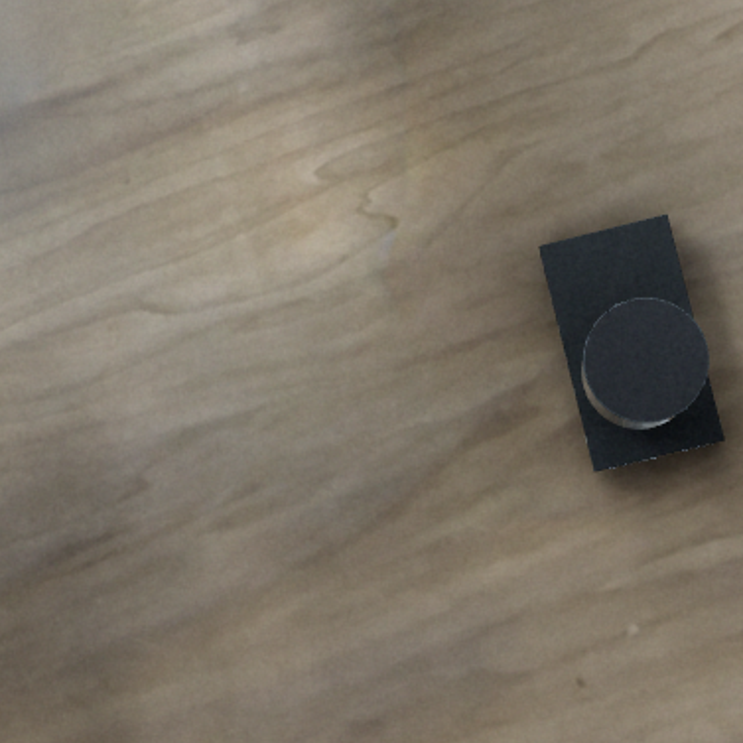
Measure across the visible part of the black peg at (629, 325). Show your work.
Physical size: about 11.6 cm
Edge pixels: (605, 228), (662, 456)
Size in the image = sqrt((662 - 605)^2 + (456 - 228)^2) = 235 px
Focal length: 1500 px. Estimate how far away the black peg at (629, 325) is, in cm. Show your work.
Depth = focal length * physical size / size in the image = 1500 * 11.6 / 235 = 74.0 cm
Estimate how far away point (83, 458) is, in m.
0.78
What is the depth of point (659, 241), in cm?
74.4
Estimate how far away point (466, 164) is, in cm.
78.1
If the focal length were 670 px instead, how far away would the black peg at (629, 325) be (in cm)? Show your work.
Depth = focal length * physical size / size in the image = 670 * 11.6 / 235 = 33.1 cm
